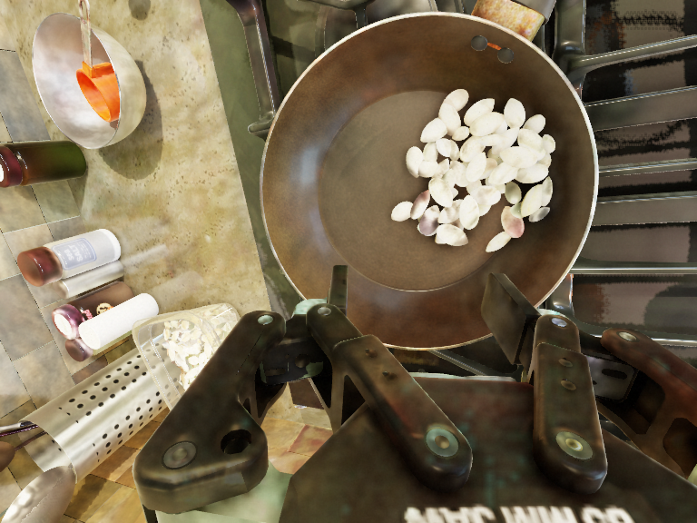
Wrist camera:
The dark canister near [39, 171] appears at a camera distance of 429mm.
The camera sees point [553, 169] at a depth of 225mm.
Checking the measuring cup near [99, 84] against point [435, 118], the one with less depth is point [435, 118].
Looking through the camera, point [468, 187] is about 247mm away.
The camera sees point [270, 429] at a depth of 494mm.
The z-distance from the camera to point [336, 198] is 267mm.
Point [287, 161] is at a depth of 248mm.
